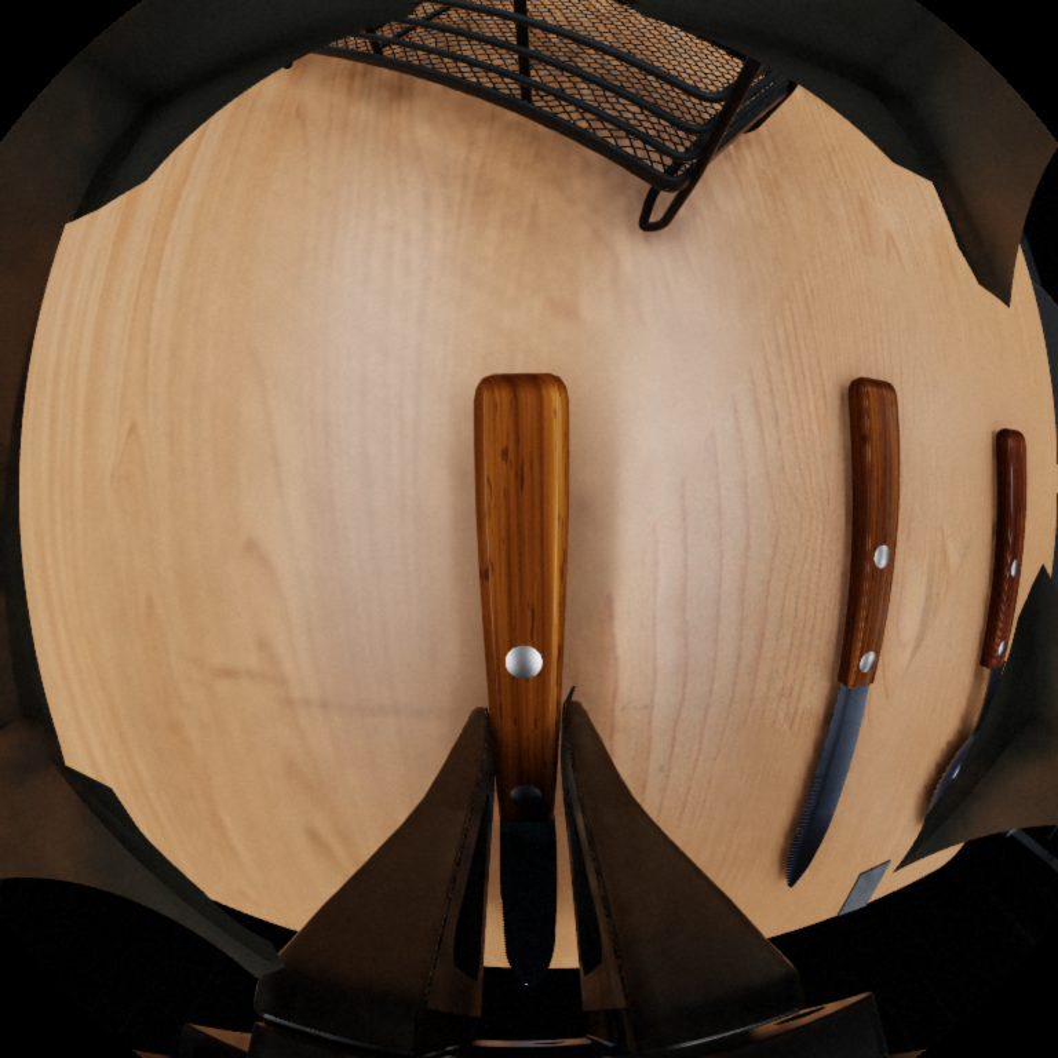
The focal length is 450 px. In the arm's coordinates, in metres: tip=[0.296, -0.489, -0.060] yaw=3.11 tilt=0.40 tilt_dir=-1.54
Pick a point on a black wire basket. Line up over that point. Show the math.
Black wire basket: at (759, 112)
Spot straight below the gripper: (530, 672)
Offset right in the image ≈ 0.066 m
Offset up in the image ≈ 0.160 m
Image right, in the arm's axes = (cos(yaw), sin(yaw)) = (cos(3.11), sin(3.11)) = (-1.000, 0.032)
Image up, in the arm's axes = (-sin(yaw), cos(yaw)) = (-0.032, -1.000)
Move = offset right × image right + offset up × image up = 0.066 × (-1.000, 0.032) + 0.160 × (-0.032, -1.000) = (-0.071, -0.158) m
Target = tip + move = (0.296, -0.489) + (-0.071, -0.158) = (0.225, -0.647) m
Distance to move = √((-0.071)² + (-0.158)²) = 0.173 m
Lined up already (within 0.02 m)? 0.173 ≥ 0.02, so no
